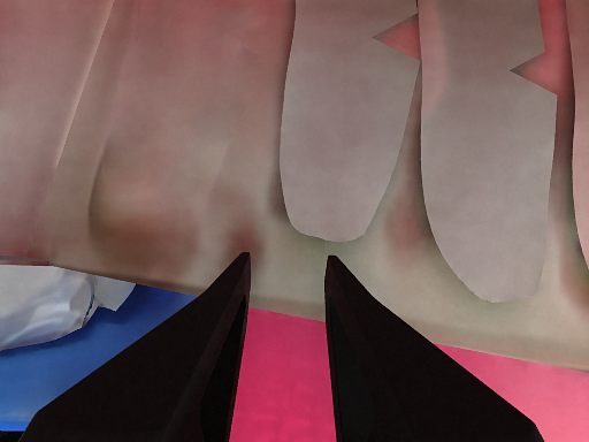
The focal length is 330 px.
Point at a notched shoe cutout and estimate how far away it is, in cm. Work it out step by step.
Location: (329, 167)
Endpoints: (283, 109), (406, 125)
Size in the image = √((406 - 283)² + (125 - 109)²) = 124 px
True size ≈ 5.9 cm
Distance = focal length × true size / size in the image = 330 × 5.9 / 124 = 15.7 cm
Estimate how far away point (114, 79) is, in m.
0.16
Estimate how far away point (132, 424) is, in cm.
4.4
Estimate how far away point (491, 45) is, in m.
0.16
